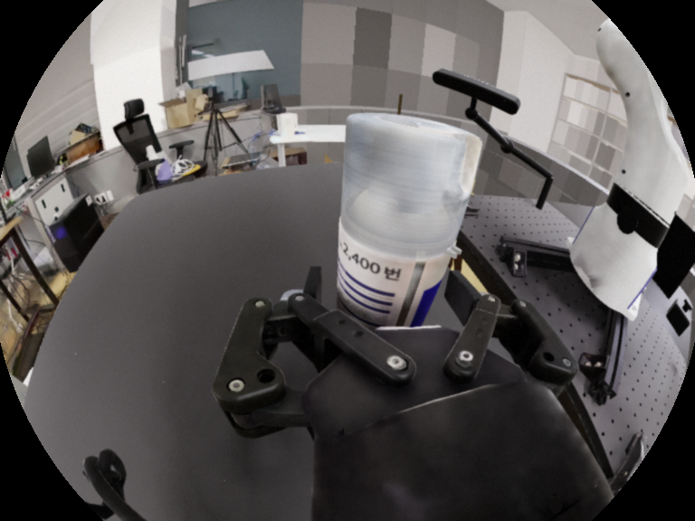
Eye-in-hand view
**Question:** What planar nudge makes the fingers point straight at the point at x=195, y=314 in cm? Just the number. Use signs: + is right and down.
**Answer:** -20.8, 8.4

**Question:** How far do the arm's fingertips sit from the point at x=436, y=74 in cm? Just the number.
**Answer:** 42.3

**Question:** How long is a straight line from the fingertips to the point at x=242, y=299 in cm? Just the number.
**Answer:** 19.2

**Question:** Determine the axial distance between the fingertips and the point at x=195, y=314. Report lengths in cm. Just the number.
**Answer:** 5.8

